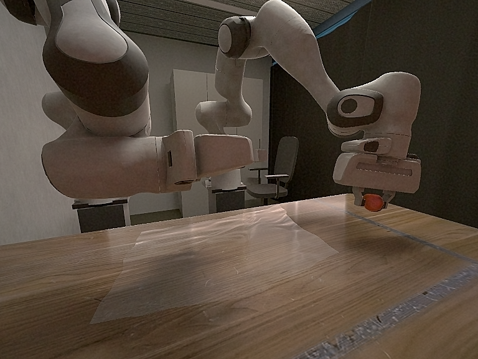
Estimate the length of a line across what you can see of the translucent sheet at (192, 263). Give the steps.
Physical size ≈ 42.7 cm
Opposite edges: (115, 279), (321, 239)
Size in pixels = √((321 − 115)² + (279 − 239)²) = 210 px
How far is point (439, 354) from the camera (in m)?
0.225
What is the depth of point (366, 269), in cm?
37.1
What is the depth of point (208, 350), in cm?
23.1
